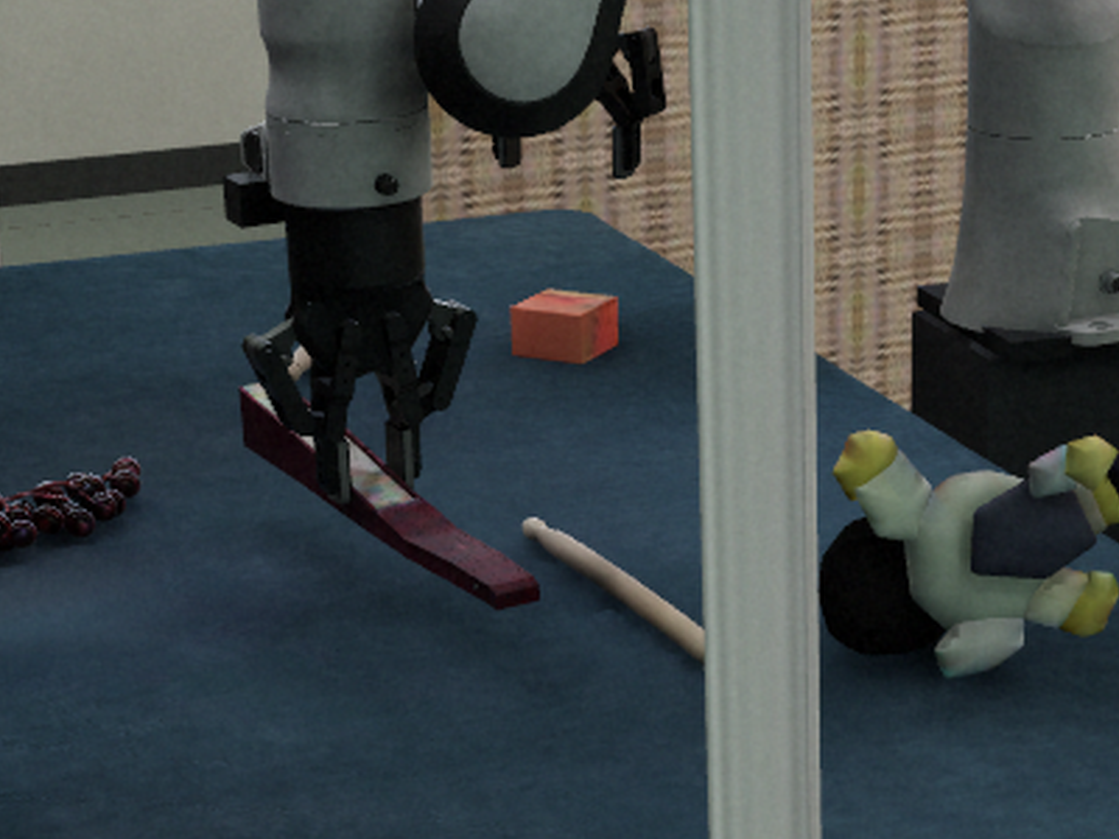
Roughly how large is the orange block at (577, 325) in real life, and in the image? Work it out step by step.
Actual size ≈ 7.8 cm
Opposite edges: (511, 325), (617, 325)
Apparent size = 617 − 511 = 106 px
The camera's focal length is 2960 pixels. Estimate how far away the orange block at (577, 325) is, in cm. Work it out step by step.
Distance from the camera = focal length × actual size / apparent size = 2960 × 7.8 / 106 = 217.8 cm
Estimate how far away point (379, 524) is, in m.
1.627
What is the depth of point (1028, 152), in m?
2.083
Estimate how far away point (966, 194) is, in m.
2.137
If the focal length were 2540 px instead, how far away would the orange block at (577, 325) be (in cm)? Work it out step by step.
Distance from the camera = focal length × actual size / apparent size = 2540 × 7.8 / 106 = 186.9 cm
